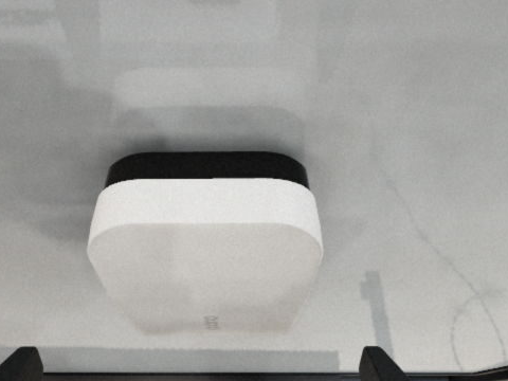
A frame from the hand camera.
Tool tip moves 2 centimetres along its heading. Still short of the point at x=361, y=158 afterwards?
Yes
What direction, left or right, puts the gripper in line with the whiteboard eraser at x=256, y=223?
My answer: right.
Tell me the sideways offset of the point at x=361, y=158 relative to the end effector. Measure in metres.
Close to 0.045 metres to the right.
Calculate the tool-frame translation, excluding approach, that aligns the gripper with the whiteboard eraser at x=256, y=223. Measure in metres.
Move the gripper 0.014 metres to the right and 0.041 metres up.
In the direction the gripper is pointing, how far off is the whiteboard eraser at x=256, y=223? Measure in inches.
Something like 0.2 inches.
